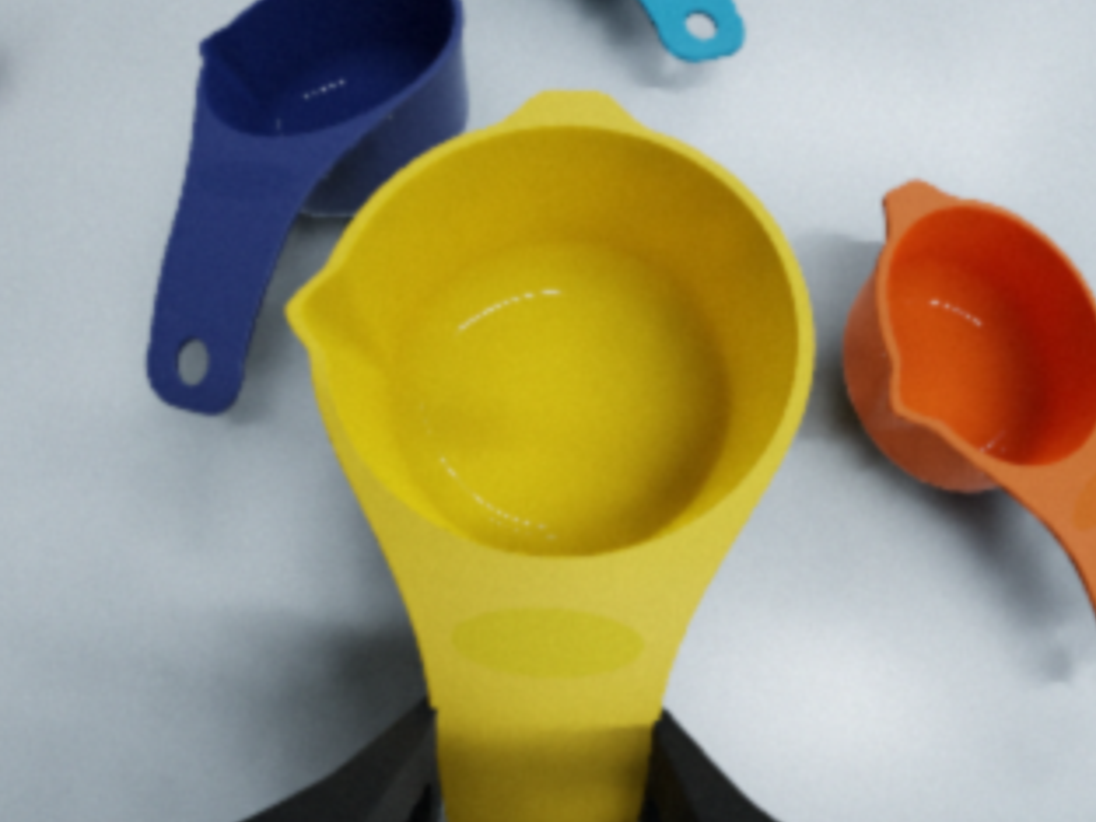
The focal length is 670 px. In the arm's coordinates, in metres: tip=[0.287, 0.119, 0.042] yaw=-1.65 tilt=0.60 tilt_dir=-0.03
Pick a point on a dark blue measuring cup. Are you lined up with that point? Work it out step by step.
Dark blue measuring cup: at (267, 106)
Going straight down, the gripper lands at: (554, 697)
Gap right in the image ~ -0.101 m
Gap up in the image ~ 0.164 m
Image right, in the arm's axes = (cos(yaw), sin(yaw)) = (cos(-1.65), sin(-1.65)) = (-0.079, -0.997)
Image up, in the arm's axes = (-sin(yaw), cos(yaw)) = (0.997, -0.079)
Move = gap right * image right + gap up * image up = -0.101 * (-0.079, -0.997) + 0.164 * (0.997, -0.079) = (0.171, 0.088) m
Goal = tip + move = (0.287, 0.119) + (0.171, 0.088) = (0.458, 0.207) m
Length of the move = sqrt(0.171**2 + 0.088**2) = 0.192 m
Lined up (within 0.02 m)? 0.192 >= 0.02, so no
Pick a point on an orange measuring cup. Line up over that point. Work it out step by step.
Orange measuring cup: at (1045, 397)
Going straight down, the gripper lands at: (554, 697)
Gap right in the image ~ 0.132 m
Gap up in the image ~ 0.078 m
Image right, in the arm's axes = (cos(yaw), sin(yaw)) = (cos(-1.65), sin(-1.65)) = (-0.079, -0.997)
Image up, in the arm's axes = (-sin(yaw), cos(yaw)) = (0.997, -0.079)
Move = gap right * image right + gap up * image up = 0.132 * (-0.079, -0.997) + 0.078 * (0.997, -0.079) = (0.067, -0.138) m
Goal = tip + move = (0.287, 0.119) + (0.067, -0.138) = (0.354, -0.019) m
Length of the move = sqrt(0.067**2 + (-0.138)**2) = 0.153 m
Lined up already (within 0.02 m)? 0.153 >= 0.02, so no
